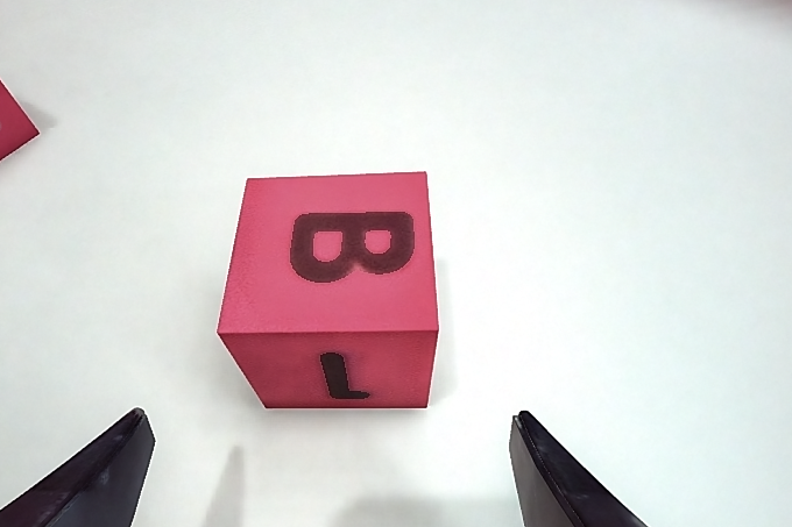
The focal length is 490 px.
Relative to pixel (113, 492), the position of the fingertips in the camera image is higher.
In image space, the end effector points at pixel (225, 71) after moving up.
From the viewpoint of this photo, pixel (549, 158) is 0.205 metres away.
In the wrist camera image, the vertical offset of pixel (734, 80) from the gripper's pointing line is 0.049 metres up.
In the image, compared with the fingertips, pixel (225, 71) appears higher.
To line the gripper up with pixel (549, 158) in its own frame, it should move 0.081 metres right and 0.024 metres up.
